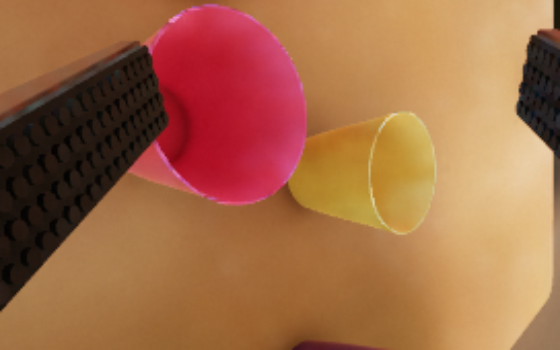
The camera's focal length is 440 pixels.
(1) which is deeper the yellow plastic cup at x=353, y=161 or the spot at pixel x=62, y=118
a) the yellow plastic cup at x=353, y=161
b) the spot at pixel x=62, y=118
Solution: a
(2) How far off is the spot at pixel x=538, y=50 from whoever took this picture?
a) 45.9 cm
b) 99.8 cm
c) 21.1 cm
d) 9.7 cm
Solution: d
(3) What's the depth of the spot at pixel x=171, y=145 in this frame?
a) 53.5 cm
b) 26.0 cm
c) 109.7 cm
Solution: b
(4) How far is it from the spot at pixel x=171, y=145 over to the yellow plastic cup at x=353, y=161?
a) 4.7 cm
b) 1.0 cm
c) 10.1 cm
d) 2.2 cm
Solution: c
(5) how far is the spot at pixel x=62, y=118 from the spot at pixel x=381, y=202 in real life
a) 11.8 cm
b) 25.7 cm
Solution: b
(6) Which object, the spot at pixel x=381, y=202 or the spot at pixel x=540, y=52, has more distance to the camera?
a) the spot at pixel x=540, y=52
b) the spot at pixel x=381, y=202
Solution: b
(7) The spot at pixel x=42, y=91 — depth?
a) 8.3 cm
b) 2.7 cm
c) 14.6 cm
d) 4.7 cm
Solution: a
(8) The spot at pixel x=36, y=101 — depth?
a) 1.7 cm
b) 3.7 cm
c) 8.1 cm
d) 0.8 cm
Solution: c
